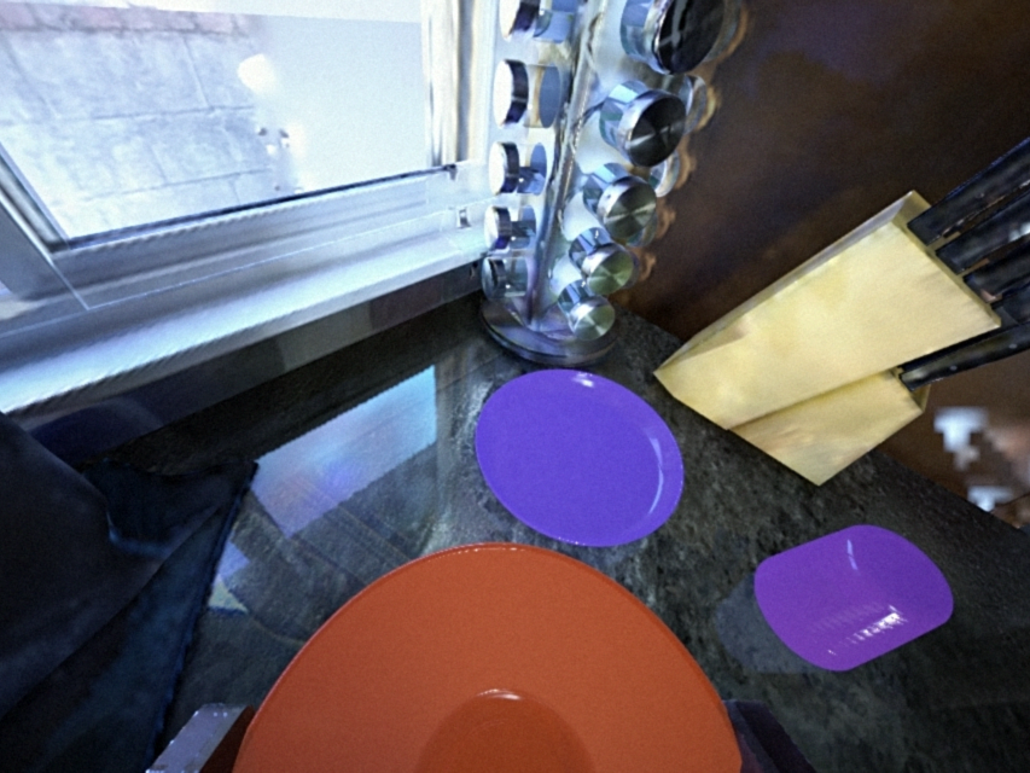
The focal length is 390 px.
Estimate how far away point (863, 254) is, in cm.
26.4
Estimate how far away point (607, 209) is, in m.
0.31
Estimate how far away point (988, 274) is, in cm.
23.9
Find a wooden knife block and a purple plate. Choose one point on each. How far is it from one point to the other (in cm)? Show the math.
Wooden knife block: pixel (758, 375), depth ~ 35.1 cm
Purple plate: pixel (605, 493), depth ~ 33.9 cm
Gap in the image plane ~ 17.5 cm
Depth gap = 35.1 - 33.9 = 1.2 cm
Straight-line distance = sqrt(gap in the image plane**2 + depth gap**2) = sqrt(17.5**2 + 1.2**2) = 17.5 cm
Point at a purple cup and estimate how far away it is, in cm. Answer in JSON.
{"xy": [855, 585], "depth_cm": 23.0}
